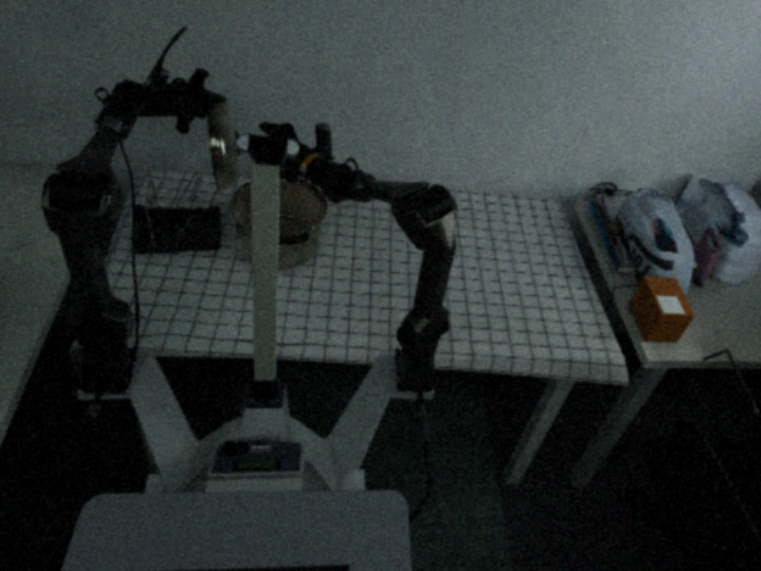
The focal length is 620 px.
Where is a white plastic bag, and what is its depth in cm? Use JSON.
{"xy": [656, 238], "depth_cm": 159.9}
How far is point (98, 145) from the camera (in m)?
1.012
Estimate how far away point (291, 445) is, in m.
1.185
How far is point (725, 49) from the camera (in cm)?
164.6
